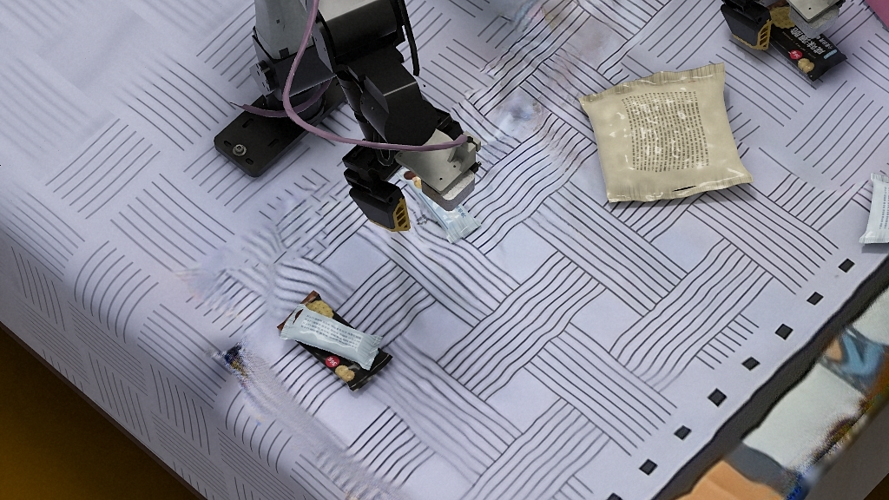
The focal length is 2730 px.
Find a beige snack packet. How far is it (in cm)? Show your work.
Location: (635, 126)
Endpoints: (598, 153), (728, 121)
Size in the image = √((728 - 598)² + (153 - 121)²) = 134 px
True size ≈ 14.9 cm
Distance = focal length × true size / size in the image = 2730 × 14.9 / 134 = 303.6 cm
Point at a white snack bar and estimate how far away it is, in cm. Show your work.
Location: (346, 345)
Endpoints: (287, 319), (375, 353)
Size in the image = √((375 - 287)² + (353 - 319)²) = 94 px
True size ≈ 10.3 cm
Distance = focal length × true size / size in the image = 2730 × 10.3 / 94 = 299.1 cm
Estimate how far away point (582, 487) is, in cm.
282.7
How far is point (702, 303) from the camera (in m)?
2.946
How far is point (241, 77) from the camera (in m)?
3.108
